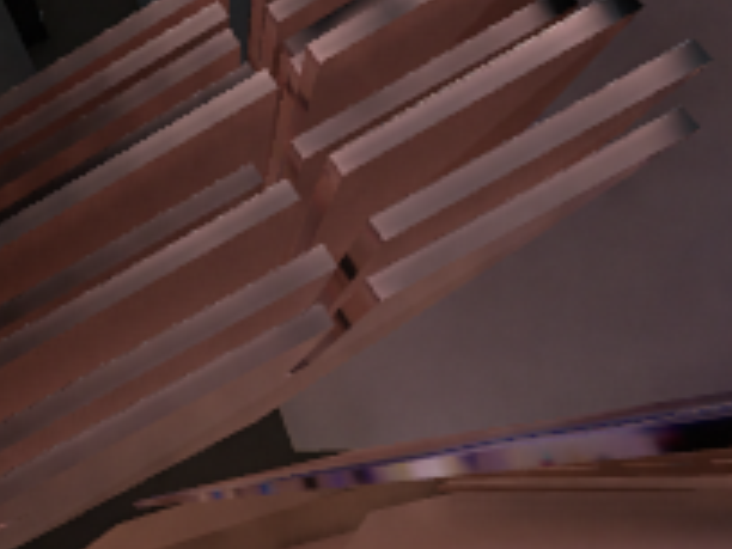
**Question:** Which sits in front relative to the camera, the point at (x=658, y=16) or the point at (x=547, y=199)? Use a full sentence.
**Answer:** Between the point at (x=658, y=16) and the point at (x=547, y=199), the one that comes first in depth is the point at (x=547, y=199).

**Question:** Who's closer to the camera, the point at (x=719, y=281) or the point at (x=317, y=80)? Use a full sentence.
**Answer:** Of the point at (x=719, y=281) and the point at (x=317, y=80), nearest the camera position is the point at (x=317, y=80).

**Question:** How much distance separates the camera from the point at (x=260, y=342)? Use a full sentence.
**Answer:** From the viewpoint of this photo, the point at (x=260, y=342) is 7.4 centimetres away.

